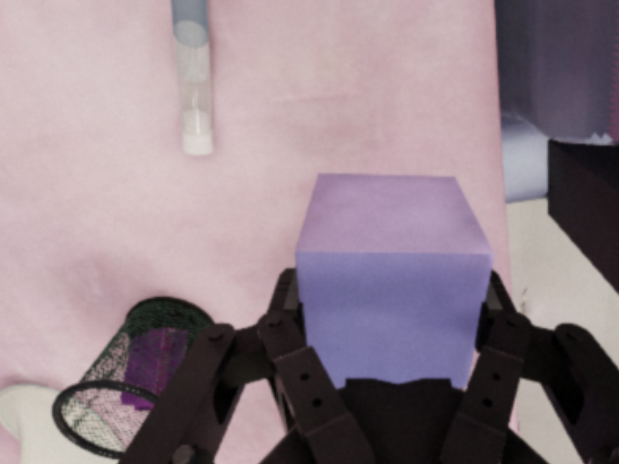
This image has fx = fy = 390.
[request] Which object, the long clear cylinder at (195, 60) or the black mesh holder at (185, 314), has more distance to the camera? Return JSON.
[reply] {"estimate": "black mesh holder"}
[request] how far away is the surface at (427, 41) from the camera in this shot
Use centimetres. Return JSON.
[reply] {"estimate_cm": 23.4}
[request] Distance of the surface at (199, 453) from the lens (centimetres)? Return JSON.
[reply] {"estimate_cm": 11.0}
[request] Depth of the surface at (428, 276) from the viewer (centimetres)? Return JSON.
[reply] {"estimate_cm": 13.3}
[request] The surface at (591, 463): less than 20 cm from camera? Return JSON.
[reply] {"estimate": true}
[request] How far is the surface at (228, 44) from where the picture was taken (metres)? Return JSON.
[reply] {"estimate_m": 0.256}
